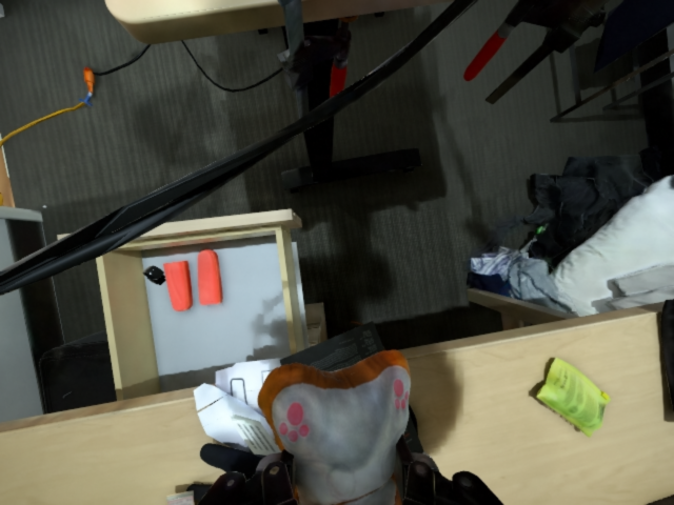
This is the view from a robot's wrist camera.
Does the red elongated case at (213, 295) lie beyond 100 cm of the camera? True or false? false
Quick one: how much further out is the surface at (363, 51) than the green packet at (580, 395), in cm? 75.3 cm
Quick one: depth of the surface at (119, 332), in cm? 39.4 cm
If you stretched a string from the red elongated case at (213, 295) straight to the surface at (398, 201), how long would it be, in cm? 88.7 cm
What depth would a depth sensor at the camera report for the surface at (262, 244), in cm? 47.0 cm
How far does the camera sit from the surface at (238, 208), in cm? 100.6 cm
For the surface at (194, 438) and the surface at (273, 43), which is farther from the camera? the surface at (273, 43)
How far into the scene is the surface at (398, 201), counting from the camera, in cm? 104.2 cm
